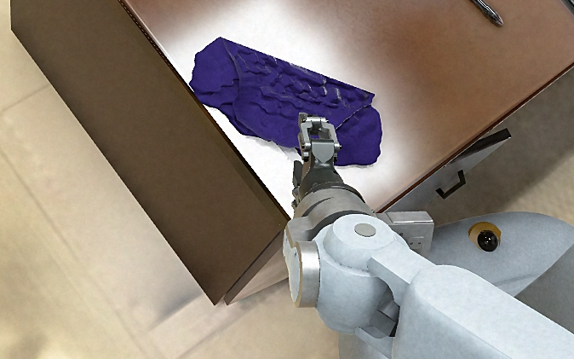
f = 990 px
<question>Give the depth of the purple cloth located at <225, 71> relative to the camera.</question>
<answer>1.25 m</answer>
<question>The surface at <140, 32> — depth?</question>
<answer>1.25 m</answer>
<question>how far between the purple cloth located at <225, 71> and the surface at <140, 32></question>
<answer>0.12 m</answer>
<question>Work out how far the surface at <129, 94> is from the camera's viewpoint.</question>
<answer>1.63 m</answer>
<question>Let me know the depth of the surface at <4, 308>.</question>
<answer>1.83 m</answer>
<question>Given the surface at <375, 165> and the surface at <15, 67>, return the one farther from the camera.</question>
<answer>the surface at <15, 67></answer>
